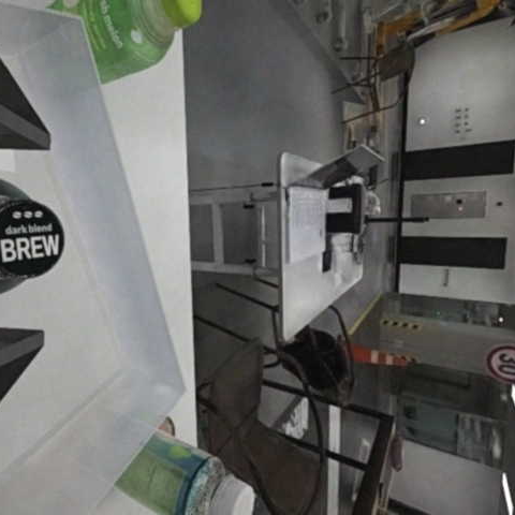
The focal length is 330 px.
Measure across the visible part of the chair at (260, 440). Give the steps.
Physical size: about 59.6 cm
Opposite edges: (257, 337), (262, 500)
Apparent size = sqrt((262 - 257)^2 + (500 - 337)^2) = 163 px
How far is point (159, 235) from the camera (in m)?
0.420
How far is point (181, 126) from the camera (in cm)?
44.6
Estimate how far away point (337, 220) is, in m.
1.345
